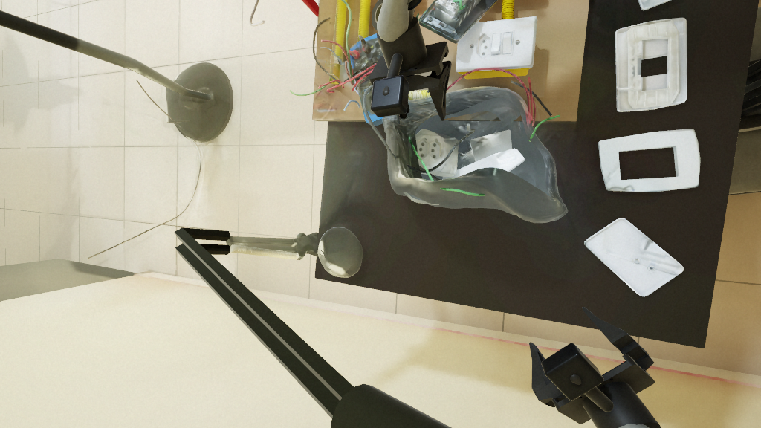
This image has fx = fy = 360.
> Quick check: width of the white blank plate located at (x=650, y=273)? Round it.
approx. 0.07 m
